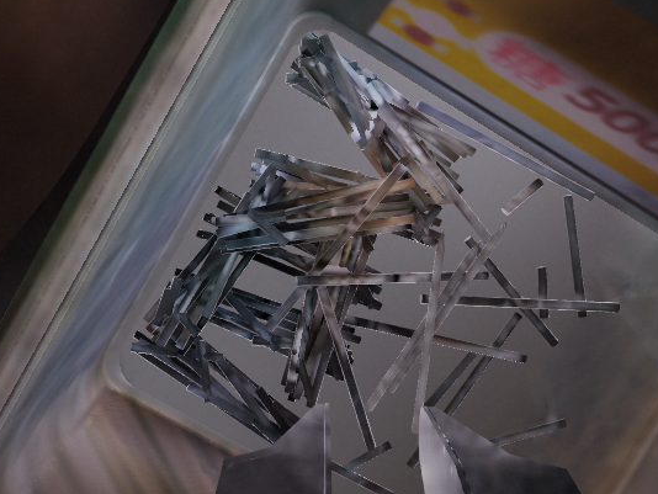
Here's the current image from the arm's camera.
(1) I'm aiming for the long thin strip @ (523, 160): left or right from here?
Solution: right
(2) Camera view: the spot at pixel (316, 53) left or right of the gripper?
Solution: left
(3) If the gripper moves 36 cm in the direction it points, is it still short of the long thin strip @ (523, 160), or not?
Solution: no
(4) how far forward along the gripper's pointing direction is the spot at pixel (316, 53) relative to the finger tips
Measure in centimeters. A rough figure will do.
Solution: 14 cm
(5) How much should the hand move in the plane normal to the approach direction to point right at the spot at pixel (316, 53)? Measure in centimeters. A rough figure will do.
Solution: left 1 cm, up 5 cm
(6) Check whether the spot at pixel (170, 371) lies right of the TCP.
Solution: no
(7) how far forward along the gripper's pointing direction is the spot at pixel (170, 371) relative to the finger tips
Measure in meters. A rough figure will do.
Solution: 0.12 m
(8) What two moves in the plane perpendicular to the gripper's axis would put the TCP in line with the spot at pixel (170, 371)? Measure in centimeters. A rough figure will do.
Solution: left 5 cm, down 4 cm
